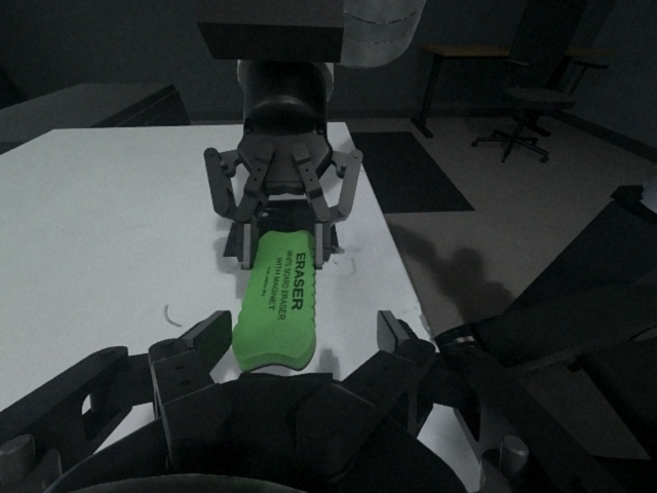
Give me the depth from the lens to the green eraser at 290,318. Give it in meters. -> 0.163 m
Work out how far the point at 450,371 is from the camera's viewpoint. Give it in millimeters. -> 88 mm
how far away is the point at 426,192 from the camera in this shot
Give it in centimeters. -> 180.3 cm
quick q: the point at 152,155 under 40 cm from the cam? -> No
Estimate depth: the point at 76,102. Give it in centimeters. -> 105.9 cm
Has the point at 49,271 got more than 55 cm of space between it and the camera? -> No
